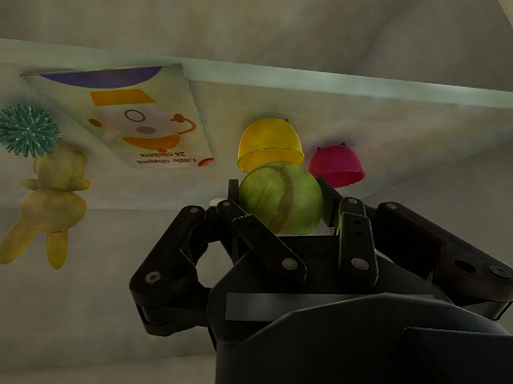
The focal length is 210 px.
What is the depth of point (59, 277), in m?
0.44
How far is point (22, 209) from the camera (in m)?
0.20
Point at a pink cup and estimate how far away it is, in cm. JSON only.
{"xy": [327, 160], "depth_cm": 21.7}
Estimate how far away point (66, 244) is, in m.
0.20
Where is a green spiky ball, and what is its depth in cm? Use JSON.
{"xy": [28, 125], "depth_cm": 15.9}
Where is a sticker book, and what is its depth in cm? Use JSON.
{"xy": [136, 131], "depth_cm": 19.5}
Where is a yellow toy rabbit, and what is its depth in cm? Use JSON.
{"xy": [59, 208], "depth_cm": 20.0}
